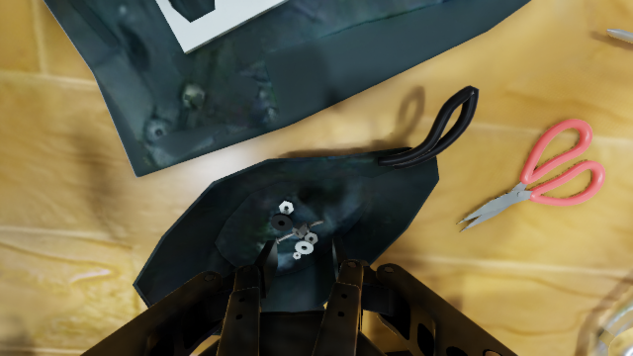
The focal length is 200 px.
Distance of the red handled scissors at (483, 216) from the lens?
8 in
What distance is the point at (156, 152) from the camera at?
7 in
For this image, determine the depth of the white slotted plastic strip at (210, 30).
6 in
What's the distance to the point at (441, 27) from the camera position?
7 in
